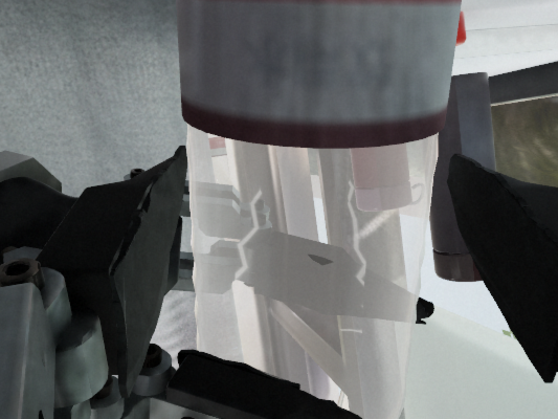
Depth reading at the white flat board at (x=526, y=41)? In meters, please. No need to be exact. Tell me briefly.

Around 0.39 meters.

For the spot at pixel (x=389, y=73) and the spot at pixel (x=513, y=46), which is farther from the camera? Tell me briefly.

The spot at pixel (x=513, y=46) is more distant.

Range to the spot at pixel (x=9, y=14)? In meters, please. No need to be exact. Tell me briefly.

0.52 meters.

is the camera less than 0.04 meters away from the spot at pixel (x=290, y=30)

no

